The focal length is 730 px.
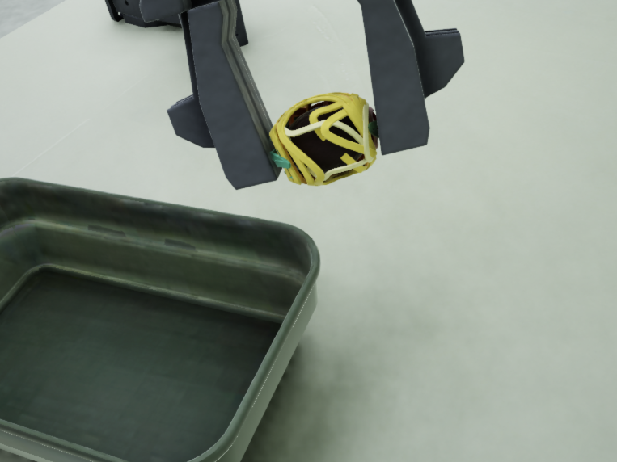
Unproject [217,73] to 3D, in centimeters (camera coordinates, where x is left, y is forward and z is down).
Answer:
(2.9, 23.3, -5.0)

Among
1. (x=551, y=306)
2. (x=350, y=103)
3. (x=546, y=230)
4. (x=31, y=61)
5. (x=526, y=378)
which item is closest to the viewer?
(x=350, y=103)

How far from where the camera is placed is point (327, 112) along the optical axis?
0.232 m

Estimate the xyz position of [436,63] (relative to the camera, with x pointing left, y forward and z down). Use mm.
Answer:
(-41, 234, -54)

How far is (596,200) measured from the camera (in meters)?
0.332

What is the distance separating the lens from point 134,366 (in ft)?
0.977

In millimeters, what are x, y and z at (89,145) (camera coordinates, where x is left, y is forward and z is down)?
(127, 424, -49)

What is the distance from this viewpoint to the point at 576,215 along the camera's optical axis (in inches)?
12.90

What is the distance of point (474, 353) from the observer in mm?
282

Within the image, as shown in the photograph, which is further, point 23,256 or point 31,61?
point 31,61

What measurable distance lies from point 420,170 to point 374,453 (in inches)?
6.15

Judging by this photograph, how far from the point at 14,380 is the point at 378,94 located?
0.626 ft

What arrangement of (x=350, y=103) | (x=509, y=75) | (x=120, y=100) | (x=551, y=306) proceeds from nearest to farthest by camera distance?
(x=350, y=103) → (x=551, y=306) → (x=509, y=75) → (x=120, y=100)

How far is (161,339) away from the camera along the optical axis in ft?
1.004

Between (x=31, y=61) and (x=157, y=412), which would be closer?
(x=157, y=412)

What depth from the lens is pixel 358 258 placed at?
1.074ft

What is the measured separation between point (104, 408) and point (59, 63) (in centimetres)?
30.0

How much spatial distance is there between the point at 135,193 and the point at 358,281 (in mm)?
138

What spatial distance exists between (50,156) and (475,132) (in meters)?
0.239

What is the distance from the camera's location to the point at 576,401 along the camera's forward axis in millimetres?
261

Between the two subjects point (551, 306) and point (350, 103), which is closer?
point (350, 103)

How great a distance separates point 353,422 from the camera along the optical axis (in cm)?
26.8

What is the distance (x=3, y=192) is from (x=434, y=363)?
20.1cm
